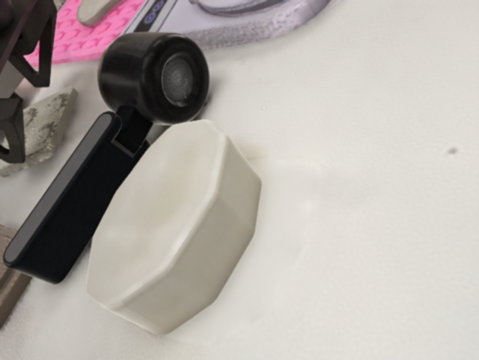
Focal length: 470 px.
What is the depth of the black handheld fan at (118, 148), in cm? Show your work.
Real span ≈ 17.2 cm
Edge pixels: (51, 284), (176, 33)
Span in pixels = √((176 - 51)² + (284 - 33)²) = 280 px
Depth = focal length · real span / span in pixels = 470 · 17.2 / 280 = 28.9 cm
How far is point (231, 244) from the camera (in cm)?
22.7
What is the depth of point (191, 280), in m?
0.21
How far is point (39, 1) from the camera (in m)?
0.38
